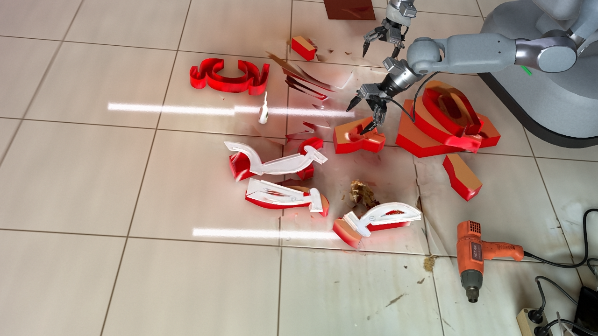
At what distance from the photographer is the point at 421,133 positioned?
180.9 centimetres

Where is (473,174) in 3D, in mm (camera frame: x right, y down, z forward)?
(531, 21, 1707)

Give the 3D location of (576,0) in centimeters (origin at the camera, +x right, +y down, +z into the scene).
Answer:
(77.7, -47.1, 157.6)

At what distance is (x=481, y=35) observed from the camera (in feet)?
5.129

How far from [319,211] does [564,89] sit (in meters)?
0.848

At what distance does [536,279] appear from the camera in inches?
56.29

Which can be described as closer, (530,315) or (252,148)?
(530,315)

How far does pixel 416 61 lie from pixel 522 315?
73.1cm

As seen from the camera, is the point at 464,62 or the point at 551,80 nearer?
the point at 464,62

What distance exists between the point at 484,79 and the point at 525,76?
20.6 centimetres

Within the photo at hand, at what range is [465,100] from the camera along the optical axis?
5.892 feet

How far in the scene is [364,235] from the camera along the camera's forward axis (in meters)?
1.517

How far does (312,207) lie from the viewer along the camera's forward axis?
5.137 ft

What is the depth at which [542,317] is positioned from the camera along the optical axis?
4.592ft

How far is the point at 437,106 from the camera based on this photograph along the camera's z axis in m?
1.764

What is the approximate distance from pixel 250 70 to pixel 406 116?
1.897ft

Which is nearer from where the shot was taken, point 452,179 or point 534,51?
point 534,51
